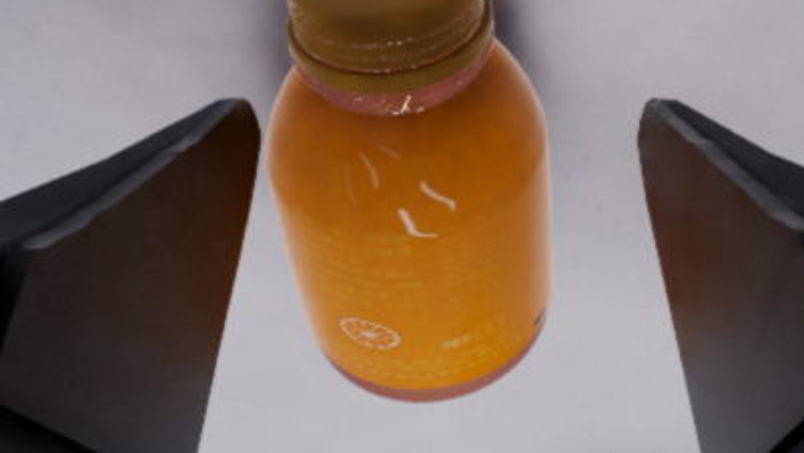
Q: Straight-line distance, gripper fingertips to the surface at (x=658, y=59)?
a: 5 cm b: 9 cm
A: b: 9 cm
